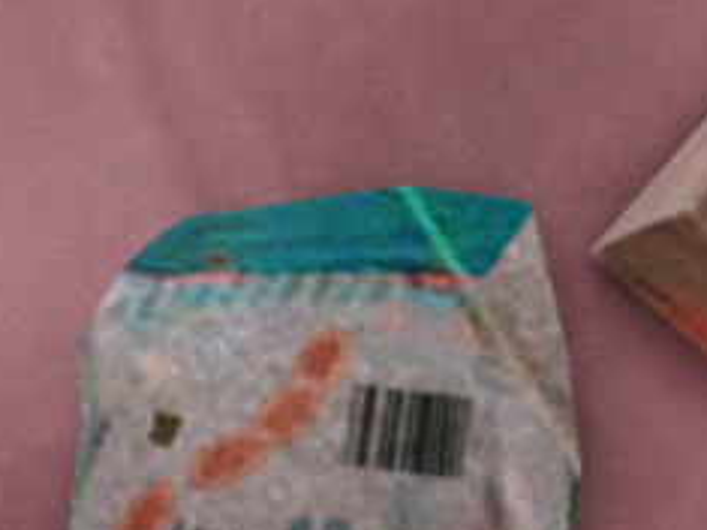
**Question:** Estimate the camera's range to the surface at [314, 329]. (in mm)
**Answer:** 142 mm or so.

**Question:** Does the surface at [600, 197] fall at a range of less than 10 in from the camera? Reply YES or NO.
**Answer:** YES

